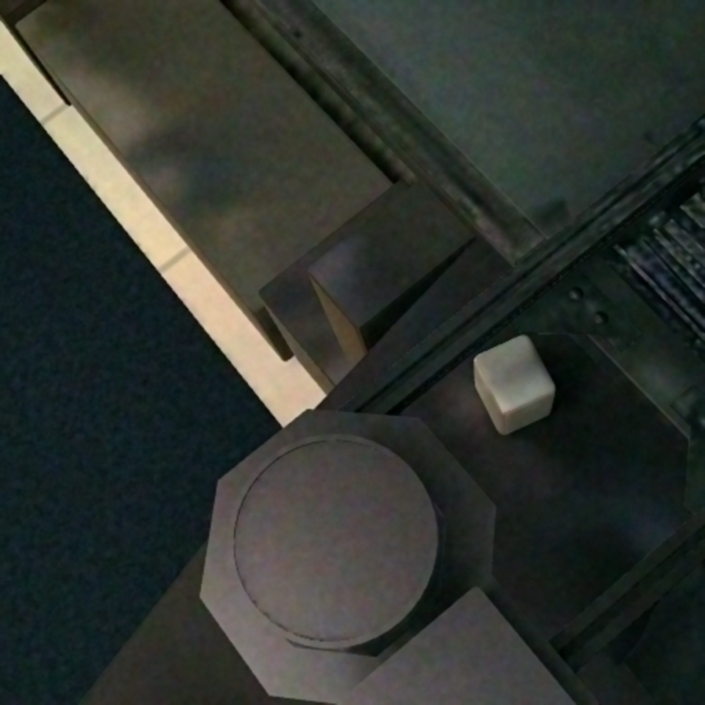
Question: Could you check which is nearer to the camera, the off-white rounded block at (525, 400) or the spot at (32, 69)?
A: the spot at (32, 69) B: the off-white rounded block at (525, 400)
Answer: B

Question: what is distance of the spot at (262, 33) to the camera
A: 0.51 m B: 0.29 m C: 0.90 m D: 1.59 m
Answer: D

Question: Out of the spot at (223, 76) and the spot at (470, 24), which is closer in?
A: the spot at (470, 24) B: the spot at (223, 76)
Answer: A

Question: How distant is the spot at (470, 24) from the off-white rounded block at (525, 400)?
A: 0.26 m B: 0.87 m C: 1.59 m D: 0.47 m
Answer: A

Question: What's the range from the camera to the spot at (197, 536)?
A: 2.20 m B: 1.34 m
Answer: B

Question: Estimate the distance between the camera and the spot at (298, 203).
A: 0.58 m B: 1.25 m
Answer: B

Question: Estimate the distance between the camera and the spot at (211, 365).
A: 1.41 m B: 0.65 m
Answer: A

